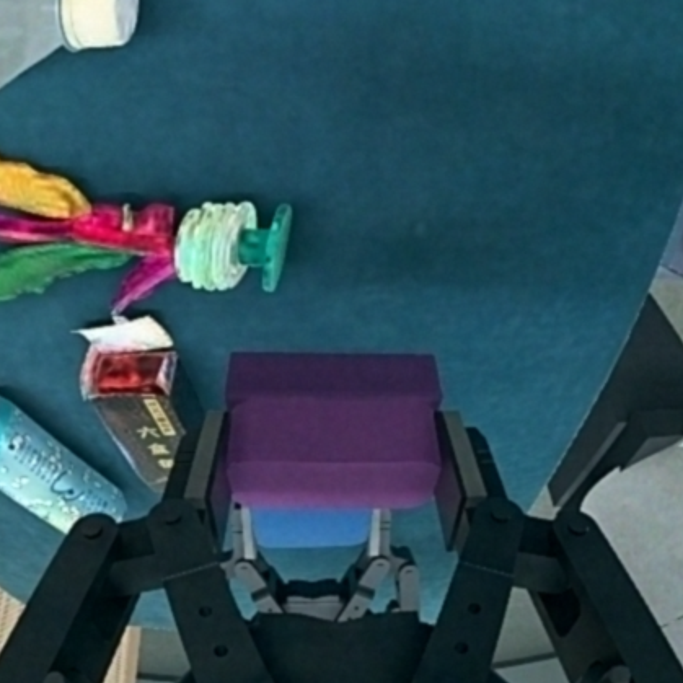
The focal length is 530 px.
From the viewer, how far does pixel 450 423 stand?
145 millimetres

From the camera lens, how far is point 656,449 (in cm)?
37.5

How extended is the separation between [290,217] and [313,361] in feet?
0.350

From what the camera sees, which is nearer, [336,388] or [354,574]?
[336,388]

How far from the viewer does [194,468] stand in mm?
126

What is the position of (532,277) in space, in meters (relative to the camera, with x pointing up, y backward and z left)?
(0.035, -0.279, -0.106)

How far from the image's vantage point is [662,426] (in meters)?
0.371

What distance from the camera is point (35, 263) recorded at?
0.779ft

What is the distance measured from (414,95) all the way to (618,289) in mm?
175

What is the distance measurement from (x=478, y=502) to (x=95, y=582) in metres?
0.090

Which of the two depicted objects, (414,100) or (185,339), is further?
(185,339)

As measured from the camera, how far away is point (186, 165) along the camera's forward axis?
0.221 metres

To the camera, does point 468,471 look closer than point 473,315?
Yes

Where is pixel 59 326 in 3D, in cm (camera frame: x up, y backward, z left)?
(0.9, -28.1, 16.7)

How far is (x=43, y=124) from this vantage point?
19.7 cm

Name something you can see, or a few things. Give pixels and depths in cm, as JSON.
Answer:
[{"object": "purple block", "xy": [323, 406], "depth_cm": 15.0}, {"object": "colourful feather shuttlecock", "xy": [227, 233], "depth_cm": 21.3}, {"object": "light blue drink can", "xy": [66, 489], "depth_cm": 33.2}]

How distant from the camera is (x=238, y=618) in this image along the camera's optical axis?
0.277ft

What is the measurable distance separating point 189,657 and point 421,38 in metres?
0.218
